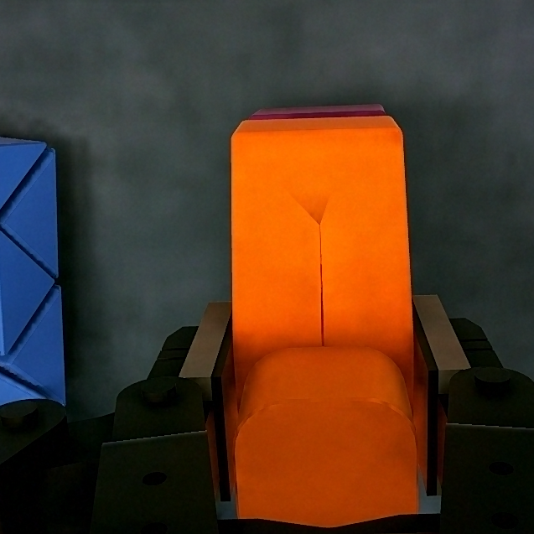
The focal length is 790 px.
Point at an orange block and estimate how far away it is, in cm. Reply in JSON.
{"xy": [322, 398], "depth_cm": 11.6}
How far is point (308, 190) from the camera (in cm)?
13.9
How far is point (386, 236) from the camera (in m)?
0.137
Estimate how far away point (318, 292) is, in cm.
13.6
